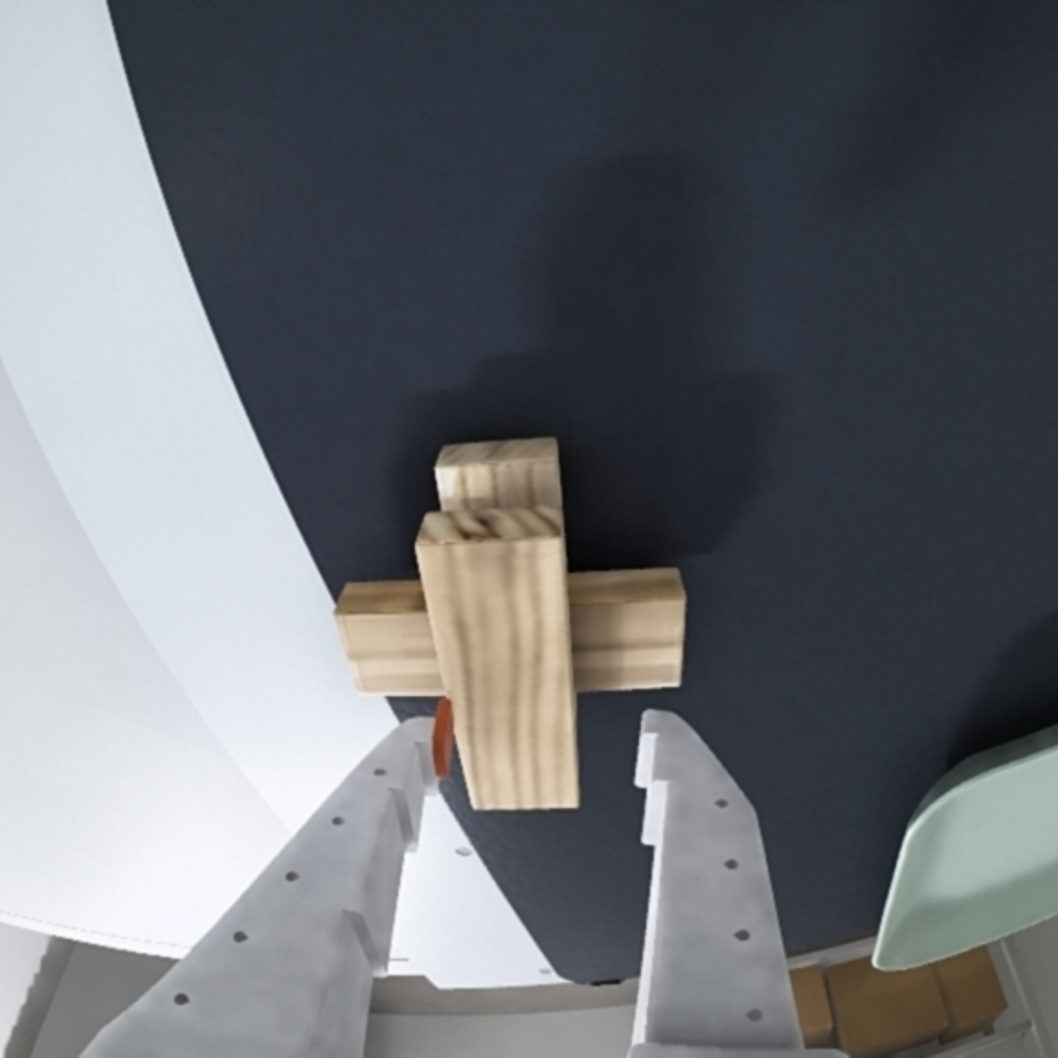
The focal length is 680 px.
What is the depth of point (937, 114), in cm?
9.0
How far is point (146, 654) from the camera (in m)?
0.17
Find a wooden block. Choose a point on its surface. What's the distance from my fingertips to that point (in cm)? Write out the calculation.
Where the fingertips would meet: pixel (544, 723), depth ≈ 10.2 cm
Wooden block: pixel (526, 691), depth ≈ 11.4 cm
Forward = object depth - fingertip depth = 11.4 - 10.2 = 1.2 cm
Right of the fingertips ≈ -0.3 cm
Down from the fingertips ≈ -0.2 cm
Straight-line distance = √(forward² + right² + down²) = √(1.2² + (-0.3)² + (-0.2)²) = 1.3 cm
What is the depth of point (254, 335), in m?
0.12
